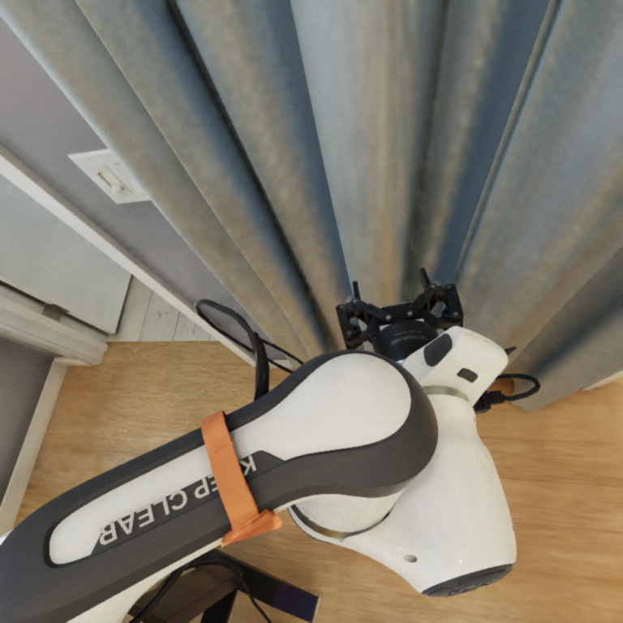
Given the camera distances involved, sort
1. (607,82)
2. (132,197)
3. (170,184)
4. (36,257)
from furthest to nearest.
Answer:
(36,257) → (132,197) → (170,184) → (607,82)

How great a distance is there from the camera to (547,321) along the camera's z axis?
0.696 meters

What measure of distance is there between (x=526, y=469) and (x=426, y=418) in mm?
1397

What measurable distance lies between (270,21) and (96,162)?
399 mm

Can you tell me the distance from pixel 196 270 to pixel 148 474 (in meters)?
0.740

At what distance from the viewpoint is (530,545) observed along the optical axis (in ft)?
4.007

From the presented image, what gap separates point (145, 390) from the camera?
175.6 cm

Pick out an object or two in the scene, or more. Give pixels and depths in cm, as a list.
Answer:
- switch plate [100, 166]: 58.1 cm

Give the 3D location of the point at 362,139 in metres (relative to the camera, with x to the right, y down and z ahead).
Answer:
(0.048, -0.164, 0.345)

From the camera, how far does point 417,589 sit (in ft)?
0.844

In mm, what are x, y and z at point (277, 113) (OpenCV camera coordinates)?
(-36, -209, 382)

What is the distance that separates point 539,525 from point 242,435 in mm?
1472

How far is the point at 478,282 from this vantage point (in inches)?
24.68

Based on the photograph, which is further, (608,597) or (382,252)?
(608,597)

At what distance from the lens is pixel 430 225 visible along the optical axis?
56.1 cm

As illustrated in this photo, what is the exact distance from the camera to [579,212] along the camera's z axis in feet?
1.342

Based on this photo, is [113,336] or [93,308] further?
[113,336]

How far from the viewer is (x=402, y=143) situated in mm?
361
